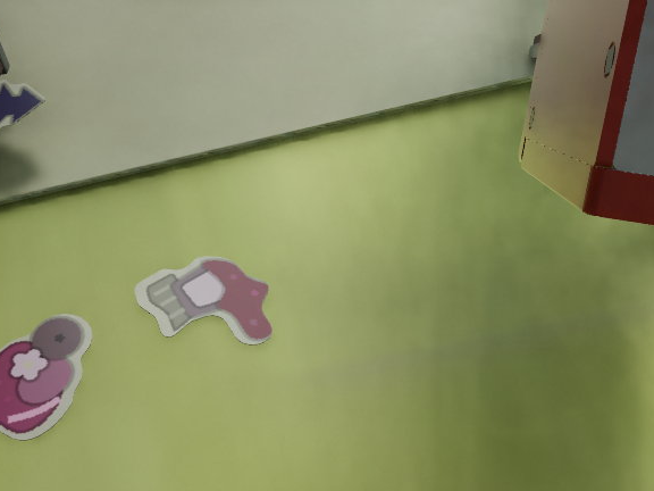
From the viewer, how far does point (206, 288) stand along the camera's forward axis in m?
0.204

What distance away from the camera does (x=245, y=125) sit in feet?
0.797

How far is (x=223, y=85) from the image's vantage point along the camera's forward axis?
0.253m

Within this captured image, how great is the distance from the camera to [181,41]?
264mm

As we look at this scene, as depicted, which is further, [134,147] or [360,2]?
[360,2]

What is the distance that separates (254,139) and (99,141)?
0.141 feet

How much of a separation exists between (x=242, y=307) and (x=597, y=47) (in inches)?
4.33

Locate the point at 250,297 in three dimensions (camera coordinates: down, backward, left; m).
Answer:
(0.012, -0.203, 0.018)

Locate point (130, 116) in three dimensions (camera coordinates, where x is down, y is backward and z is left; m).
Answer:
(-0.037, -0.241, 0.056)

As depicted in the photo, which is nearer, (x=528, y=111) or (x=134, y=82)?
(x=528, y=111)

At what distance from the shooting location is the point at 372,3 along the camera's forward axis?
28.6 cm

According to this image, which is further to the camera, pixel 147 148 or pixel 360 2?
pixel 360 2

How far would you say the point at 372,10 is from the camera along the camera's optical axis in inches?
11.16

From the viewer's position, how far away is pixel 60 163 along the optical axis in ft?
0.741

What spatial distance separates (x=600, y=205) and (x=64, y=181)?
15.5cm

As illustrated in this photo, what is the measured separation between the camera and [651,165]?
0.105m

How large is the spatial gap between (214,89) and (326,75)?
0.035 metres
